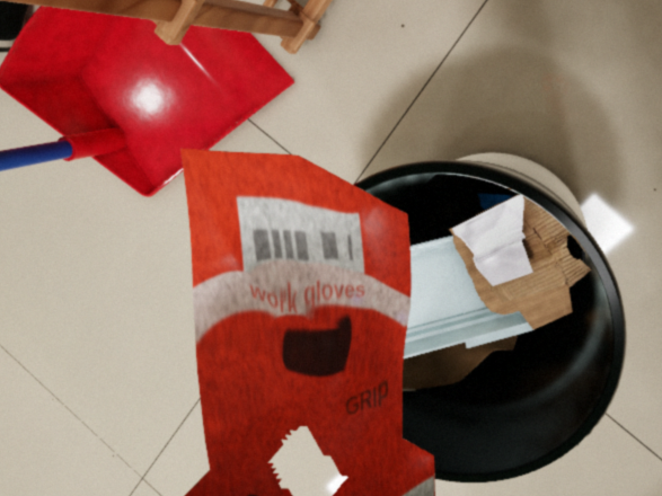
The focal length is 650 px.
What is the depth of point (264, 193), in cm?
15.8
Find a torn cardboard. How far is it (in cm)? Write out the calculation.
Position in the image: (532, 280)
Edges: (474, 288), (567, 241)
Apparent size = √((567 - 474)² + (288 - 241)²) = 104 px
True size ≈ 9.8 cm
Distance = focal length · true size / apparent size = 650 · 9.8 / 104 = 61.3 cm
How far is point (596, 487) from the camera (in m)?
0.791
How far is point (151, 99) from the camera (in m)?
0.868
